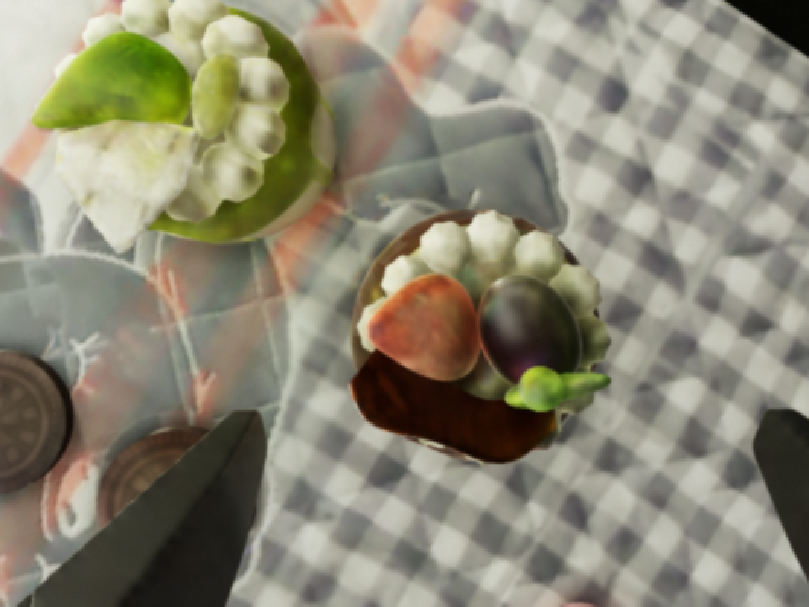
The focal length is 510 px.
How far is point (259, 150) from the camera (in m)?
0.125
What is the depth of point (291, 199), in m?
0.144
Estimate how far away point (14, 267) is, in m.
0.169
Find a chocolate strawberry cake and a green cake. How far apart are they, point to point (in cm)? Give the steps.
Chocolate strawberry cake: at (434, 350), depth ≈ 10.3 cm
Green cake: at (137, 130), depth ≈ 11.7 cm
Gap in the image plane ≈ 8.4 cm
Depth gap = 11.7 − 10.3 = 1.4 cm
Straight-line distance = √(gap in the image plane² + depth gap²) = √(8.4² + 1.4²) = 8.5 cm
